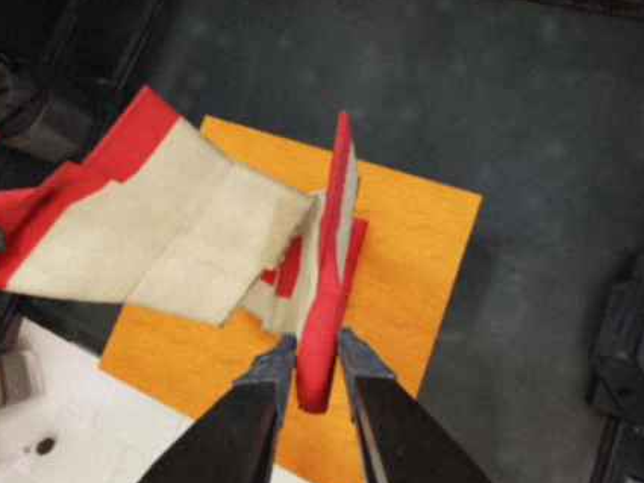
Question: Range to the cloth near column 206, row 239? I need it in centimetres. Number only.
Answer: 23.7

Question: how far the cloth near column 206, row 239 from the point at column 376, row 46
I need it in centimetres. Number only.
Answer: 43.8

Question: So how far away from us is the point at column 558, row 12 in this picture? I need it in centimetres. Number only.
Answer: 45.5

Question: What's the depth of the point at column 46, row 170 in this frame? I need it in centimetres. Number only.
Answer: 52.3

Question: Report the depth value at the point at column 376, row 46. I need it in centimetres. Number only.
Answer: 49.5

